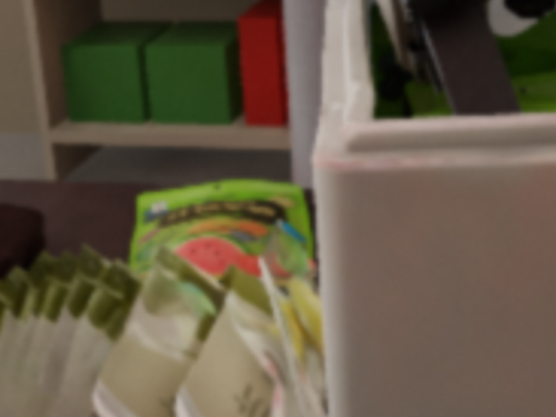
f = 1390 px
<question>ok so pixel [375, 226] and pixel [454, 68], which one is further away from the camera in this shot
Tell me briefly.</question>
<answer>Pixel [454, 68] is deeper.</answer>
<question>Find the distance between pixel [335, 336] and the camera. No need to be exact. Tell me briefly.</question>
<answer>That's 53 cm.</answer>
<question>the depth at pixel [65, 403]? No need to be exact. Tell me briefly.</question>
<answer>I'd estimate 56 cm.</answer>
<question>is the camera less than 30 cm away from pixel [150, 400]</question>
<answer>No</answer>
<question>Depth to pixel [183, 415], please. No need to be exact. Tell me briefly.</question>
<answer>54 cm or so.</answer>
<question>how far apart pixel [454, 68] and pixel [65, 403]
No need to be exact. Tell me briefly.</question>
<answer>Close to 22 cm.</answer>
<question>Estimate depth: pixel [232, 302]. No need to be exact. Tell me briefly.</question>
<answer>It's roughly 61 cm from the lens.</answer>
